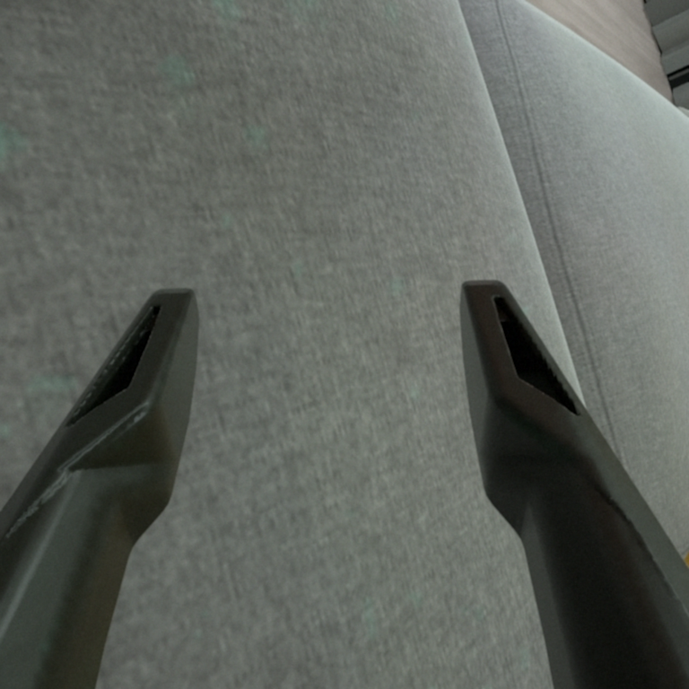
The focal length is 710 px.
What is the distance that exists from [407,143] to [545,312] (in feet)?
0.478

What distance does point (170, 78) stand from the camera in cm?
18.9

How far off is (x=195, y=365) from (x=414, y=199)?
0.189 meters

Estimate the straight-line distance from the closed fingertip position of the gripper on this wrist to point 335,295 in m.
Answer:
0.115

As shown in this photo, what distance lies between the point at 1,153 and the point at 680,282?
0.688 metres

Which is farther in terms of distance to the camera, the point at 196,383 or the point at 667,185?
the point at 667,185

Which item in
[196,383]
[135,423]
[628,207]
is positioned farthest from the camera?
[628,207]

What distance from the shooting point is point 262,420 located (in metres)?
0.185

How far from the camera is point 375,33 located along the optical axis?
283 mm

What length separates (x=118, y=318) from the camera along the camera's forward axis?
162 mm

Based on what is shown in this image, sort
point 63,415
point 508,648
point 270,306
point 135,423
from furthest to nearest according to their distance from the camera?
point 508,648
point 270,306
point 63,415
point 135,423

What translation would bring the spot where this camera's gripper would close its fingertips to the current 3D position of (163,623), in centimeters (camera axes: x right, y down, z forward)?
(-3.7, 6.6, 4.9)

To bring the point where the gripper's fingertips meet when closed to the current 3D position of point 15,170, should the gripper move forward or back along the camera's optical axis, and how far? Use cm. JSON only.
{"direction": "forward", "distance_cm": 4.7}

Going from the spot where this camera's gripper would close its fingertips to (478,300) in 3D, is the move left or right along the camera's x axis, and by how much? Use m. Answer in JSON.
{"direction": "right", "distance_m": 0.020}

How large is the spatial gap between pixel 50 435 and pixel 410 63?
227 millimetres

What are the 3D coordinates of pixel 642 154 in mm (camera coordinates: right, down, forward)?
(308, -196, 734)

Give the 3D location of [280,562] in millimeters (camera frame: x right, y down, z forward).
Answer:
(-16, 55, 179)

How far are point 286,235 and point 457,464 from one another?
0.340ft

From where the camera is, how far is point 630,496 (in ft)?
0.222

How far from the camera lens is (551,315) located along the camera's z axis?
15.62 inches

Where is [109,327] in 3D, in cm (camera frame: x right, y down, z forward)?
(-5.3, -0.4, 15.9)

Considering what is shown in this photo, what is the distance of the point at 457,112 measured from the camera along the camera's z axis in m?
0.335

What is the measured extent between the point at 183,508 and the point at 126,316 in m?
0.046

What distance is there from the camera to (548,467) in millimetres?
74

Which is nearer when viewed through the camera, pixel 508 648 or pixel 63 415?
pixel 63 415

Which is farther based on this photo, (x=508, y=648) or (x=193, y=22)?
(x=508, y=648)

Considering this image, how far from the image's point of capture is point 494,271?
32.0 centimetres
